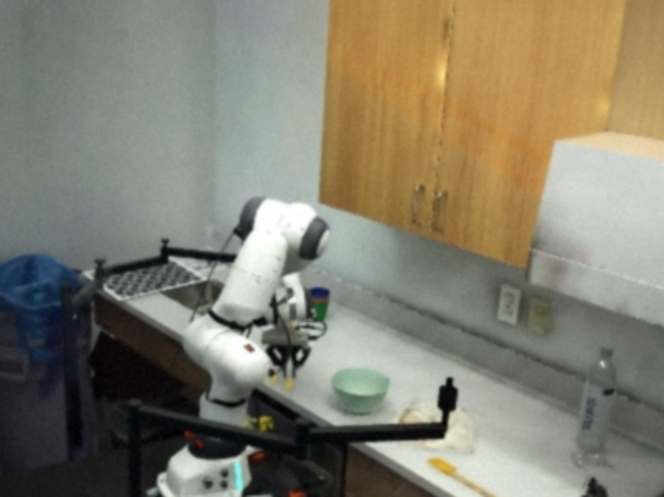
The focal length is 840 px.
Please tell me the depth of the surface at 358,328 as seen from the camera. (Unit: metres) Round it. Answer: 2.9 m.
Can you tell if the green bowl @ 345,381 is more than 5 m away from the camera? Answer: No.
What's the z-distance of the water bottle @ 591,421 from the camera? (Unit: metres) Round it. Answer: 2.2 m.
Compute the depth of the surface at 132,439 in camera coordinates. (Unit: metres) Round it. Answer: 1.5 m.
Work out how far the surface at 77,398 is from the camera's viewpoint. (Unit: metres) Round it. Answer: 2.2 m.
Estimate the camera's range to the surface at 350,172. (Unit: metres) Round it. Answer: 2.5 m.
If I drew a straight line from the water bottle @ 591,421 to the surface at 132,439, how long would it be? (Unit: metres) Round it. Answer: 1.3 m.
